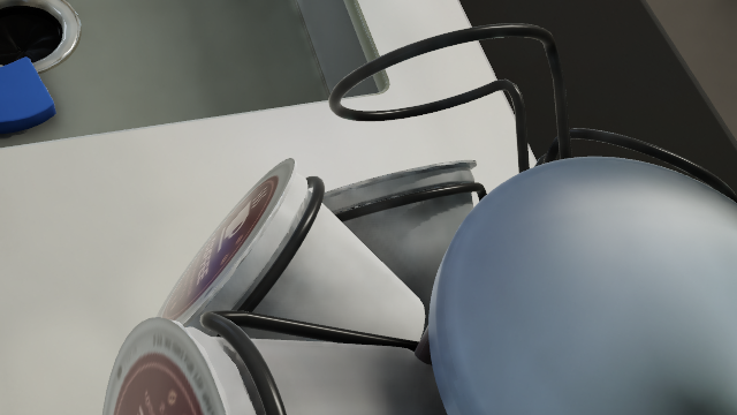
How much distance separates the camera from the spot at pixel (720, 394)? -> Approximately 114 mm.
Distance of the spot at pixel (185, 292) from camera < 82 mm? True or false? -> False.
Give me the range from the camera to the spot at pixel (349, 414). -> Approximately 114 mm.
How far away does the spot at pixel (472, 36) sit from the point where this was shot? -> Approximately 148 mm.
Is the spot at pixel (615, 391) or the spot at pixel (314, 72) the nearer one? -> The spot at pixel (615, 391).
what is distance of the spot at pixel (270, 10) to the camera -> Approximately 843 mm.
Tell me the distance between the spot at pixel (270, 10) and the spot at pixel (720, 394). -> Approximately 780 mm.
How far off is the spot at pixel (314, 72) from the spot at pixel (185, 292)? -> Approximately 656 mm.
